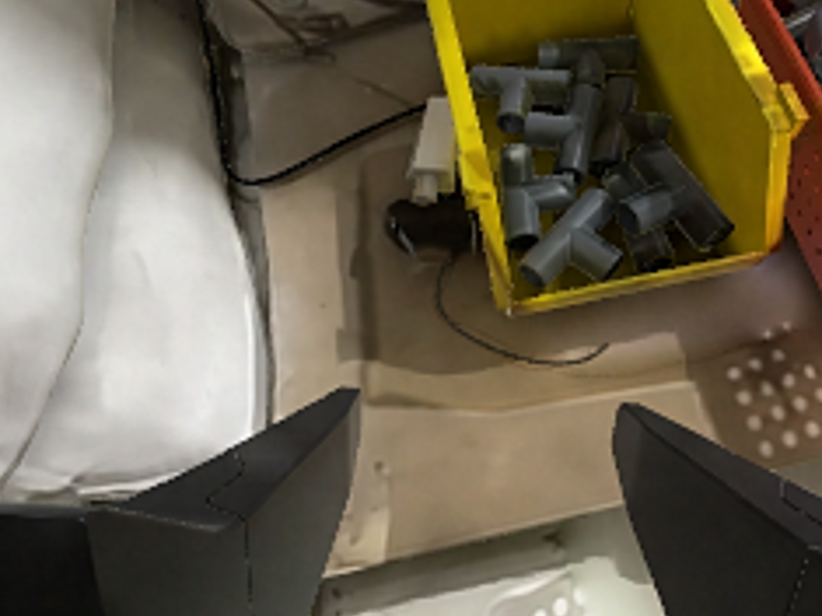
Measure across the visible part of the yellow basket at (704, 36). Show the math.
True size ≈ 14.7 cm
Opposite edges: (455, 131), (765, 67)
Apparent size = √((765 - 455)² + (131 - 67)²) = 317 px
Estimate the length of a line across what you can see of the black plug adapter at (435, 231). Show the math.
True size ≈ 4.8 cm
Opposite edges: (395, 231), (475, 231)
Apparent size = 475 - 395 = 80 px
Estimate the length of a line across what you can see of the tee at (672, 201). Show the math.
True size ≈ 4.2 cm
Opposite edges: (633, 235), (695, 182)
Apparent size = √((695 - 633)² + (235 - 182)²) = 82 px
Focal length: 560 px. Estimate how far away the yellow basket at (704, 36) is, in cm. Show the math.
Depth = focal length × true size / apparent size = 560 × 14.7 / 317 = 26.0 cm
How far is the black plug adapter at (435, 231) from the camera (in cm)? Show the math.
Depth = focal length × true size / apparent size = 560 × 4.8 / 80 = 33.6 cm
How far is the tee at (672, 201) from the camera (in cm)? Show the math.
Depth = focal length × true size / apparent size = 560 × 4.2 / 82 = 28.7 cm
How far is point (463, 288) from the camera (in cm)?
33.6
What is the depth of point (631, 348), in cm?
30.9
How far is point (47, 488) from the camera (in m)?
0.297
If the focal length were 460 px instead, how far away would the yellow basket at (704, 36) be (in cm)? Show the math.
Depth = focal length × true size / apparent size = 460 × 14.7 / 317 = 21.3 cm
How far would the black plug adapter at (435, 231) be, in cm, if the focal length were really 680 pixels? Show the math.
Depth = focal length × true size / apparent size = 680 × 4.8 / 80 = 40.8 cm
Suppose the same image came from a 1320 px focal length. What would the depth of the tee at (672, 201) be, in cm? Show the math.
Depth = focal length × true size / apparent size = 1320 × 4.2 / 82 = 67.6 cm
